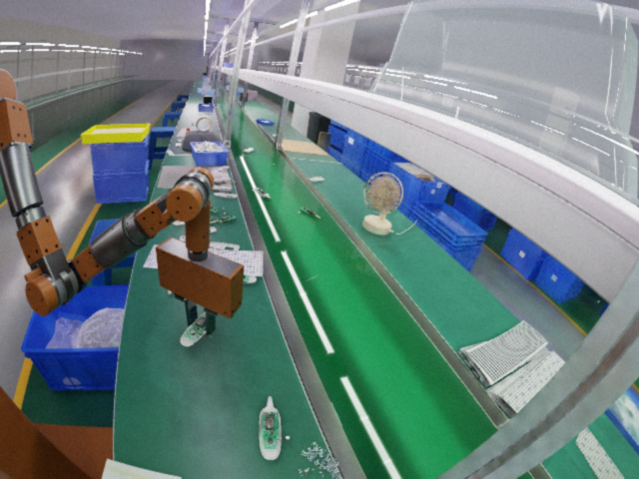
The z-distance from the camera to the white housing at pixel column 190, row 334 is 54 cm.
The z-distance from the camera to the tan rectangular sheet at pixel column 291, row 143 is 219 cm.
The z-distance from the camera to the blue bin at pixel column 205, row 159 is 145 cm.
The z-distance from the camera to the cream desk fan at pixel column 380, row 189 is 109 cm.
